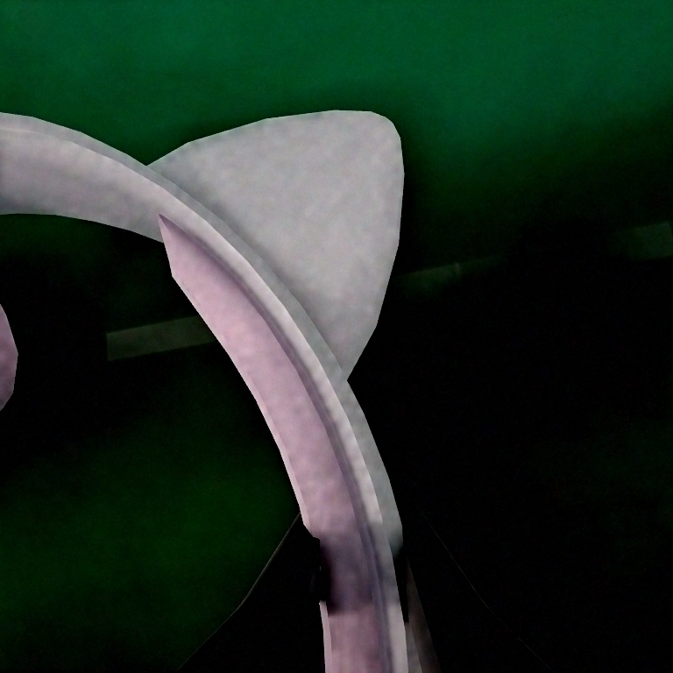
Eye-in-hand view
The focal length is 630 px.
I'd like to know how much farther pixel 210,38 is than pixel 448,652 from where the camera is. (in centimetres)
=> 10.3
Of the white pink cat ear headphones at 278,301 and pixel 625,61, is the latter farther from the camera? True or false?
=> true
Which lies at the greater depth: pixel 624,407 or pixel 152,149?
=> pixel 152,149
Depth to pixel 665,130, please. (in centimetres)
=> 13.2
